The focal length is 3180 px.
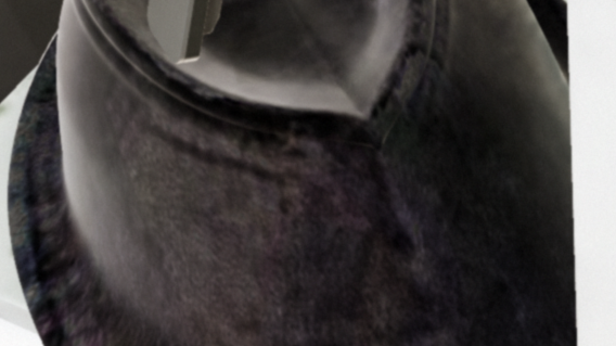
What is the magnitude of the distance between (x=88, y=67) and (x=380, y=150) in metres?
0.120

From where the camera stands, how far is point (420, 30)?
0.914m

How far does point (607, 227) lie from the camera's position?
827mm

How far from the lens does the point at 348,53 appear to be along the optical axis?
3.070 ft

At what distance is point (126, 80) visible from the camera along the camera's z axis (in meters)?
0.942

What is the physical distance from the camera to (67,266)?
1.017 meters

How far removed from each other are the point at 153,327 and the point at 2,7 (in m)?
1.028

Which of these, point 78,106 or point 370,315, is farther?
point 78,106

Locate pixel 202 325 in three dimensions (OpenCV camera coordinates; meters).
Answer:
(-0.032, 0.046, 0.955)

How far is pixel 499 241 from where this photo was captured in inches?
36.50

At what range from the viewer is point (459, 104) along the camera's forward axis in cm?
91.9

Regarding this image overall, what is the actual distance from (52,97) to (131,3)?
0.407 ft

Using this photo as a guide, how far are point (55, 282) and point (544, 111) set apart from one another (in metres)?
0.170

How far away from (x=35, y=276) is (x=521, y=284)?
172 millimetres

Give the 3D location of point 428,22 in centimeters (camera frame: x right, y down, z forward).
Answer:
(3.5, -4.4, 92.0)

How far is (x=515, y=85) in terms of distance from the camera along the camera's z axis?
3.121 ft

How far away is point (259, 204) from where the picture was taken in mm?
918

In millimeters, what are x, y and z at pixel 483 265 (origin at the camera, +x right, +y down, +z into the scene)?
(51, 27, 924)

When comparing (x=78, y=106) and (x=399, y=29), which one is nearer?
(x=399, y=29)

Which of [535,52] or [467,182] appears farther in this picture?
[535,52]

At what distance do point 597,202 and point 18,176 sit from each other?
0.287 m
